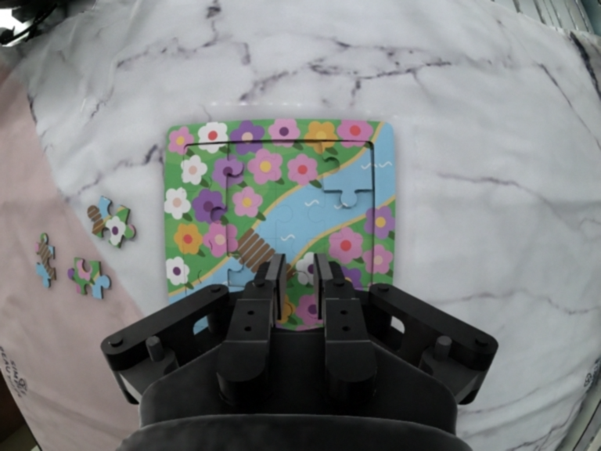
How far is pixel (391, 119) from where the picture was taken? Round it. 17 cm
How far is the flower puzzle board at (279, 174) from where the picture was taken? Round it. 17 cm
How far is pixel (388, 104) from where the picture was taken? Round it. 17 cm
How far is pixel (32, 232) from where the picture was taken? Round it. 18 cm
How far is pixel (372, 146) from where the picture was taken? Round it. 17 cm
